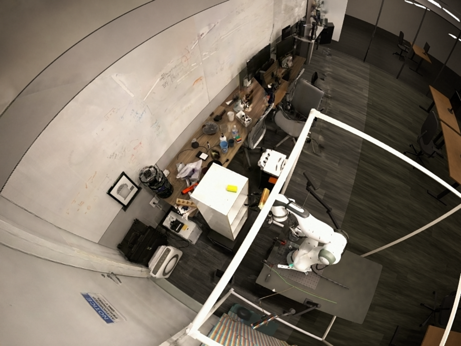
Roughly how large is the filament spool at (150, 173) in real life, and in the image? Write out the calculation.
True size ≈ 19.5 cm
Edges: (142, 183), (156, 168)
Size in the image = √((156 - 142)² + (183 - 168)²) = 21 px
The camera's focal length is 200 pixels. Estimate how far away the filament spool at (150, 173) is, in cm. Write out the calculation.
Depth = focal length × true size / size in the image = 200 × 19.5 / 21 = 185.7 cm
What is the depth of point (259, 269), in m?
2.37
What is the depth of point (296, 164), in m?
3.09
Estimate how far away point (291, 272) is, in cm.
152.8
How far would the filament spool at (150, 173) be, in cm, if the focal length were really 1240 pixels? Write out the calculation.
Depth = focal length × true size / size in the image = 1240 × 19.5 / 21 = 1151.4 cm
